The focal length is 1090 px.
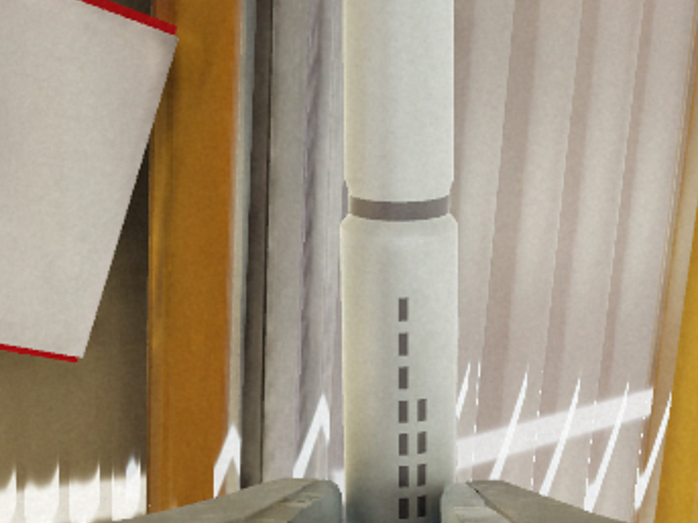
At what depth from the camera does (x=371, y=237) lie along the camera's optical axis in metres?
0.09

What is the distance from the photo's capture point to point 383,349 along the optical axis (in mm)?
90

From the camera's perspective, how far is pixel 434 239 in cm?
8.8

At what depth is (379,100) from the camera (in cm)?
8.6

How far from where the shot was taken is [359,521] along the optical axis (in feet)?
0.31

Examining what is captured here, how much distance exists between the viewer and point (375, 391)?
0.09 meters

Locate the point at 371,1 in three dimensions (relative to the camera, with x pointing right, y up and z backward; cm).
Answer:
(0.2, 2.0, -8.4)

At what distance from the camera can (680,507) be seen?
0.428 feet

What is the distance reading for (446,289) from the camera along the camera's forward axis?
0.297ft

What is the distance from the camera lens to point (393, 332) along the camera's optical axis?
90 millimetres

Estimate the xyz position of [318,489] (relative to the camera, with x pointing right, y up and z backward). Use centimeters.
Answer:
(-0.2, -1.8, -8.6)
